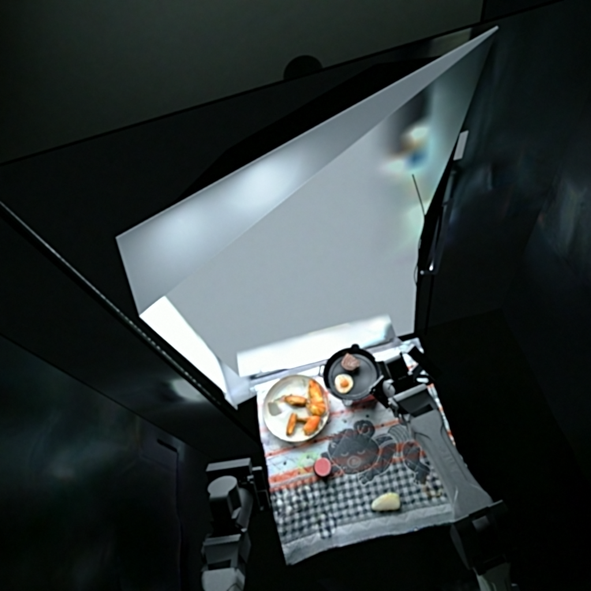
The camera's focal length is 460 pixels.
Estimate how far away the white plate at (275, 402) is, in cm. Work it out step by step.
True span ≈ 19.4 cm
Edge pixels: (295, 373), (295, 441)
Apparent span = 441 - 373 = 68 px
Depth = focal length · true span / apparent span = 460 · 19.4 / 68 = 131.2 cm
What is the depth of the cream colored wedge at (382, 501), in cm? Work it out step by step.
True span ≈ 6.7 cm
Edge pixels: (372, 502), (399, 500)
Apparent span = √((399 - 372)² + (502 - 500)²) = 27 px
Depth = focal length · true span / apparent span = 460 · 6.7 / 27 = 114.1 cm
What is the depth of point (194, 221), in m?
0.87
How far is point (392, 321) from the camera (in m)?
1.51
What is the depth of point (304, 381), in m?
1.35
